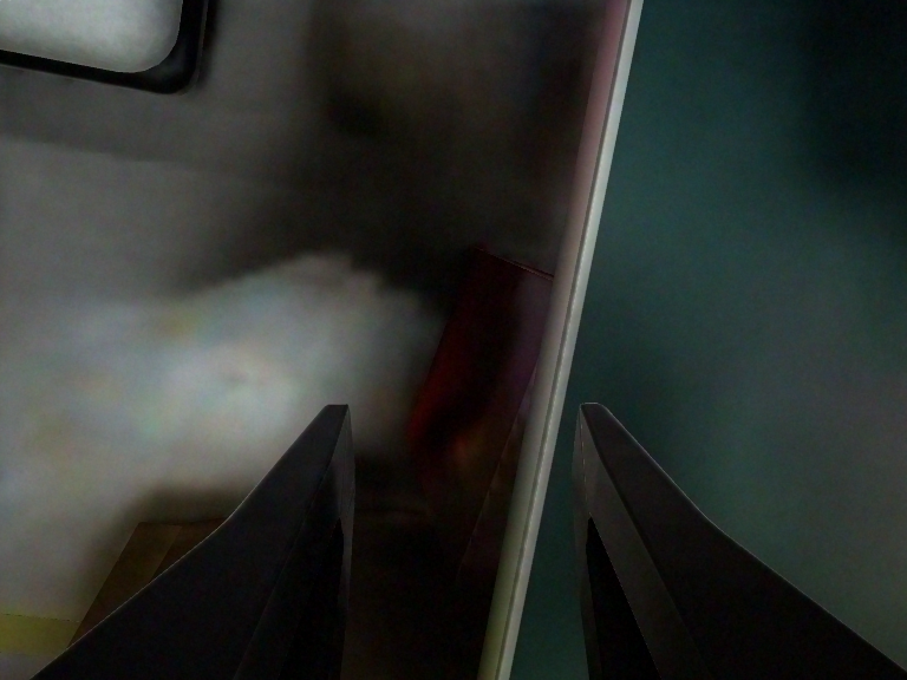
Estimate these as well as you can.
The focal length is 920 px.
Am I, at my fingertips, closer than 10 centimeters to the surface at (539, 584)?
Yes.
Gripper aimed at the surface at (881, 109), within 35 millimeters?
No.
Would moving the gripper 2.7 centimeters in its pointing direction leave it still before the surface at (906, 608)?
Yes.
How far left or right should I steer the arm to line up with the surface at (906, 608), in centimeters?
Approximately 10.1 centimeters to the right.
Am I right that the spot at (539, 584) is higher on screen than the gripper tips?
No.
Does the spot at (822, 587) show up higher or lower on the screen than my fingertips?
The spot at (822, 587) is lower in the image.
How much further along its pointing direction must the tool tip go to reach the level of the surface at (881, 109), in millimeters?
88 millimeters in the pointing direction.
